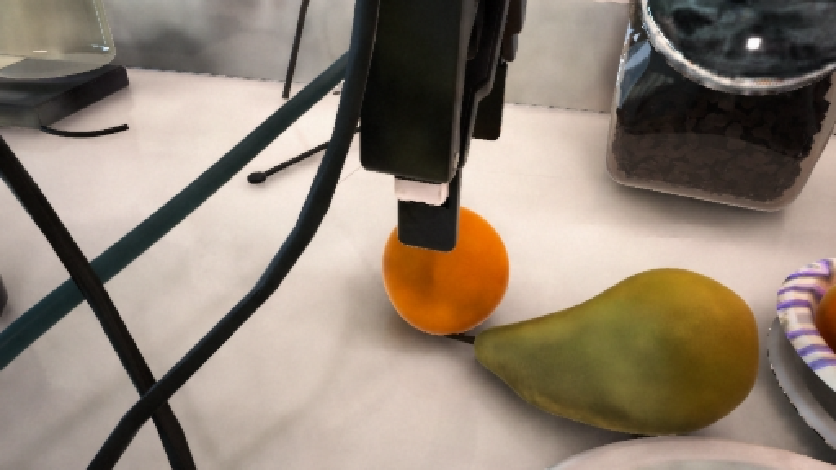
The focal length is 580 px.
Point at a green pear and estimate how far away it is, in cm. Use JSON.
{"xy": [609, 350], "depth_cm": 22.8}
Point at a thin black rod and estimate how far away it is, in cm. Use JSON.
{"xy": [270, 172], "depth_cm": 44.1}
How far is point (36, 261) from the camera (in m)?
0.345
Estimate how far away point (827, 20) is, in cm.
31.6
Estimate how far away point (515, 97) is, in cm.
58.8
